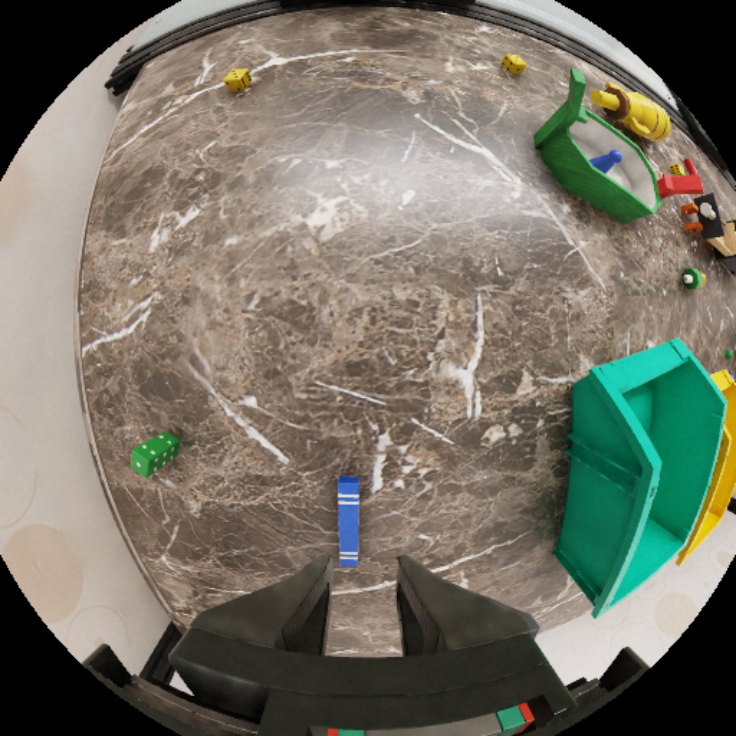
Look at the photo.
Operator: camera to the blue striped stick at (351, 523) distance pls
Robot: Depth: 0.153 m.
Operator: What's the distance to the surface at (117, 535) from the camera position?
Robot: 0.201 m, roughly.
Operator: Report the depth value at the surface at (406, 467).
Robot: It's about 0.158 m away.
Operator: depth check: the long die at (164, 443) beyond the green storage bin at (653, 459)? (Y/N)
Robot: Y
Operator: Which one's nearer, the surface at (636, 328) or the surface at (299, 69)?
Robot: That would be the surface at (299, 69).
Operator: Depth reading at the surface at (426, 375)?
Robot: About 0.151 m.
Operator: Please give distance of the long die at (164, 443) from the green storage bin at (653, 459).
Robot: ~0.269 m
